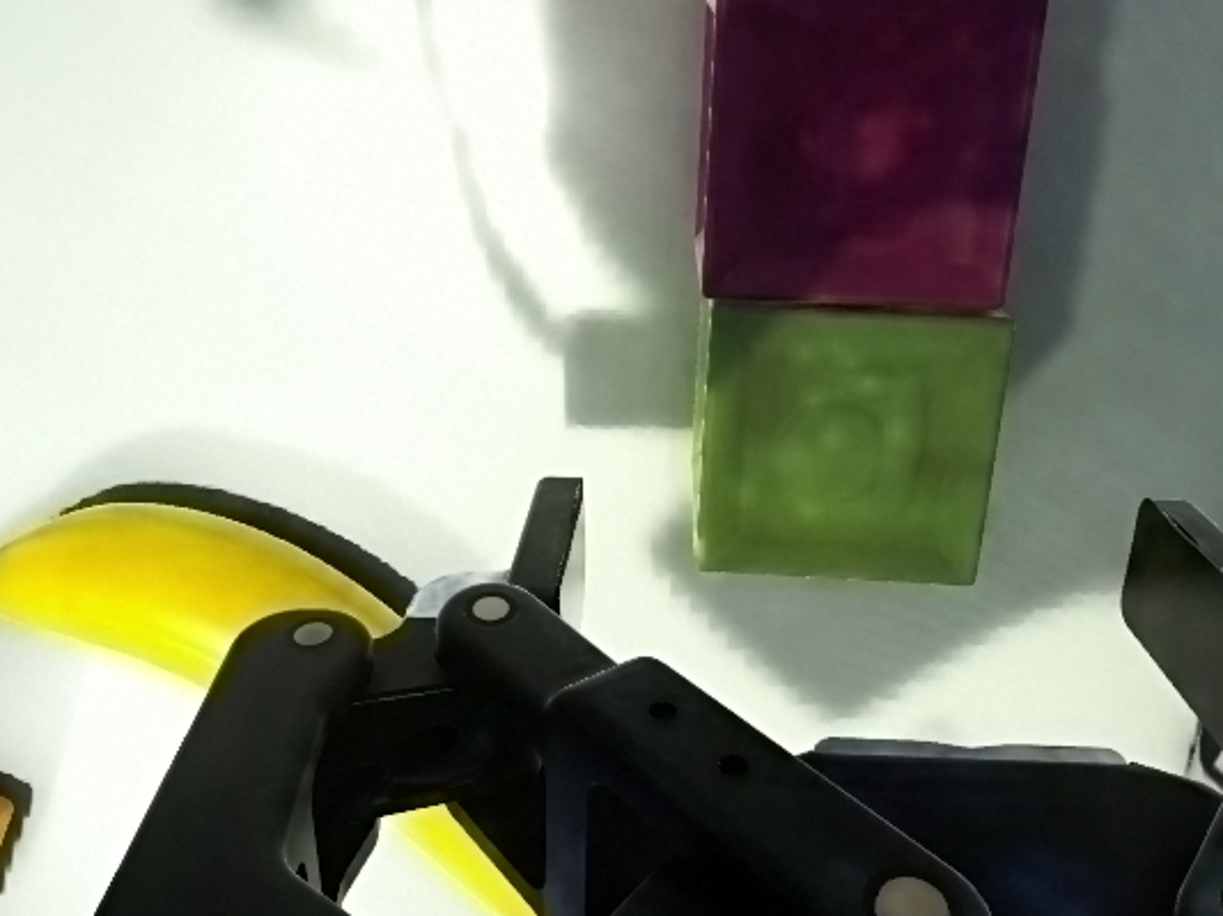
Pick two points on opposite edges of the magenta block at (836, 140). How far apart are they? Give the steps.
Real size ~ 5.5 cm
Edges: (700, 135), (1027, 148)
Size in the image = sqrt((1027 - 700)**2 + (148 - 135)**2) = 327 px
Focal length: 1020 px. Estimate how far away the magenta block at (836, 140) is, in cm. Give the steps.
Depth = focal length * real size / size in the image = 1020 * 5.5 / 327 = 17.2 cm
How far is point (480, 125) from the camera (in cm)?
22.4
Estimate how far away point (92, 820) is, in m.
0.284
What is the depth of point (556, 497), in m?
0.148
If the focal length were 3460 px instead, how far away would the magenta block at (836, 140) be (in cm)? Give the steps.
Depth = focal length * real size / size in the image = 3460 * 5.5 / 327 = 58.2 cm
